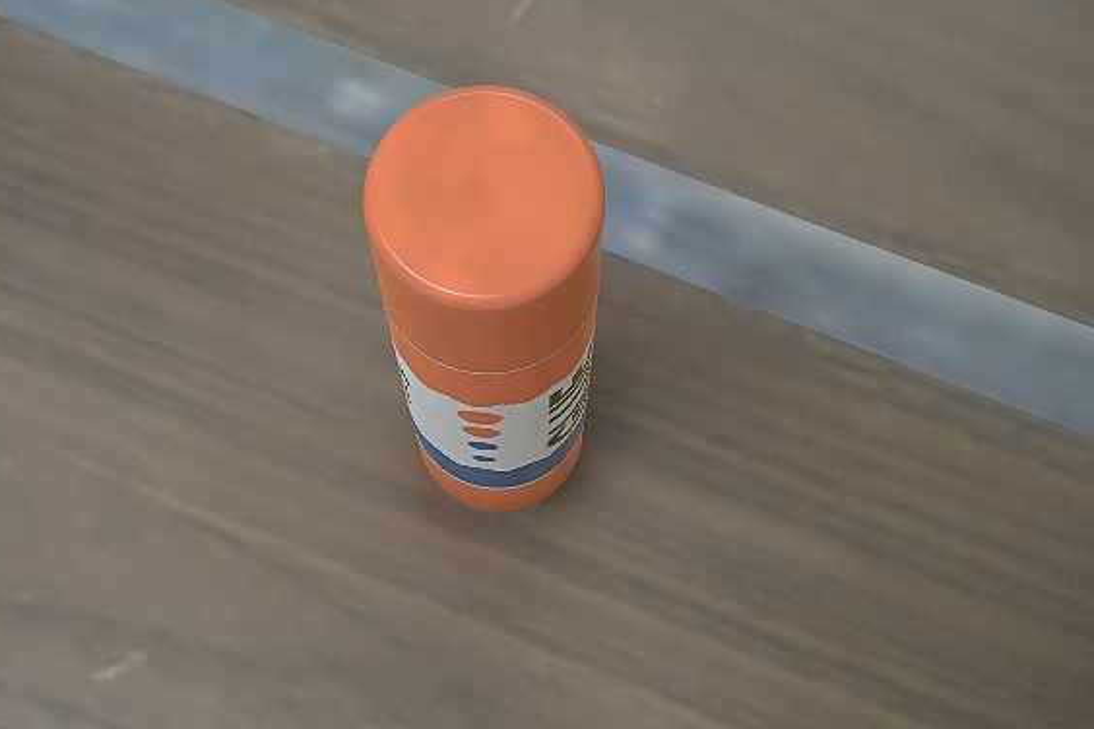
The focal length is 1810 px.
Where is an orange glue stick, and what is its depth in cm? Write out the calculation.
Pixel: (460, 437)
Endpoints: (409, 411), (587, 393)
Size in the image = √((587 - 409)² + (411 - 393)²) = 179 px
Physical size ≈ 2.6 cm
Distance = focal length · physical size / size in the image = 1810 · 2.6 / 179 = 26.3 cm
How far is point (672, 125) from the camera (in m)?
0.316
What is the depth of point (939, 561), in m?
0.288
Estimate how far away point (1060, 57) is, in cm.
31.8
